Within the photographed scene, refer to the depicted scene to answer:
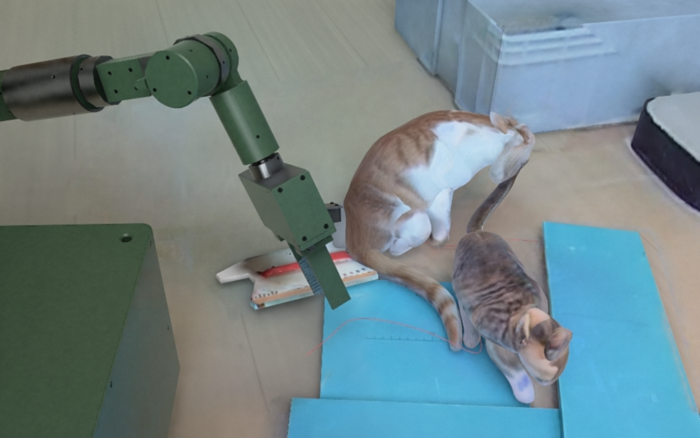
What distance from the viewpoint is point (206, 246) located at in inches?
37.64

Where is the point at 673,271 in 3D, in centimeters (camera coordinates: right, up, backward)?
(45.3, -7.3, -93.5)

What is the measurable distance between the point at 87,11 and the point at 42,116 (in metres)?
1.084

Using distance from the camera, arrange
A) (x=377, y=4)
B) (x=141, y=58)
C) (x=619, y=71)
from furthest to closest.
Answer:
(x=377, y=4) → (x=619, y=71) → (x=141, y=58)

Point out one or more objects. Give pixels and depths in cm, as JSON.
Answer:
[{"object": "white board", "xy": [284, 282], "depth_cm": 87.6}, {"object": "grey tabby kitten", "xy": [487, 313], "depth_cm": 73.5}]

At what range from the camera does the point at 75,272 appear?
1.811 ft

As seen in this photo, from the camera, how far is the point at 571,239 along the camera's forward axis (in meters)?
0.938

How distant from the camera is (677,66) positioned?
1217 mm

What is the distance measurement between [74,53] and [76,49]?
1.8 centimetres

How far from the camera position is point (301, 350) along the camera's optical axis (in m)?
0.806

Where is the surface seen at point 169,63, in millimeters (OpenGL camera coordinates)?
(-163, 140, -601)

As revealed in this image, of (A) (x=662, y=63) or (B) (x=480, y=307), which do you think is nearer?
(B) (x=480, y=307)

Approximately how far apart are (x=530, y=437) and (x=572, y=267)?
279mm

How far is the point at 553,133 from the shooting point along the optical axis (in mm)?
1233

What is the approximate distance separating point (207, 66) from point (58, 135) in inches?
27.05

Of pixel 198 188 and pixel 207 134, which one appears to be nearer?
pixel 198 188

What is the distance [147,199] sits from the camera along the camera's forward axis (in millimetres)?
1042

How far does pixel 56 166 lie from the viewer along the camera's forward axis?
1.109 metres
